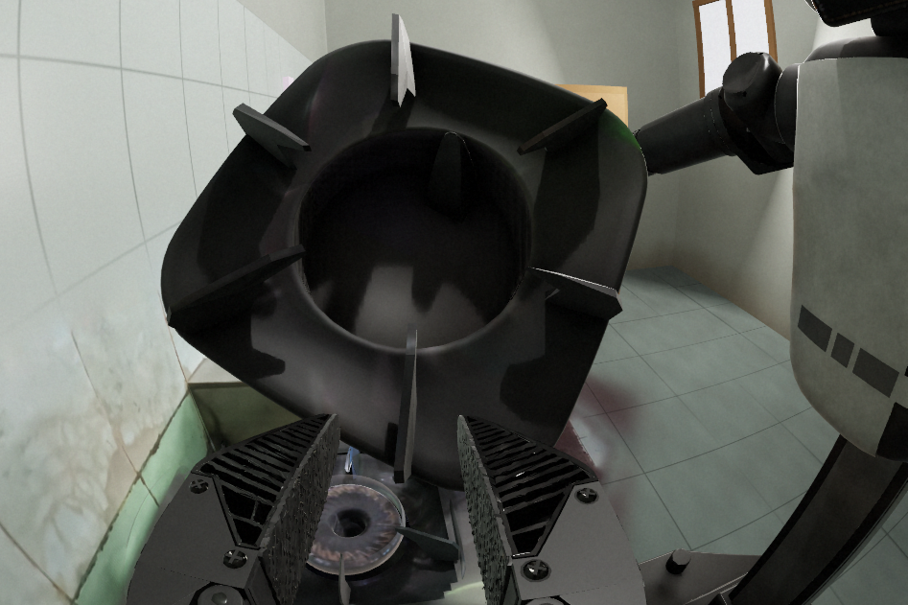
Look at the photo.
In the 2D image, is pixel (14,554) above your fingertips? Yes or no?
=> No.
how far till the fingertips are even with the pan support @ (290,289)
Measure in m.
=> 0.083 meters.
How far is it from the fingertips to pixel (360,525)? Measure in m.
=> 0.356 meters.
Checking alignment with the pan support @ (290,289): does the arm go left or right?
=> Left.
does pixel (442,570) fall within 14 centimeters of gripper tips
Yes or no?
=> No.
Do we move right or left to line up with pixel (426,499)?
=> Right.
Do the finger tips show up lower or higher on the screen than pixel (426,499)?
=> Higher.
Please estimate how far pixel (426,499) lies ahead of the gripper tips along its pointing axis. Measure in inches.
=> 9.5 inches.
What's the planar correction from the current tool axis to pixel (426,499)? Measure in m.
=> Right 0.016 meters; down 0.262 meters.
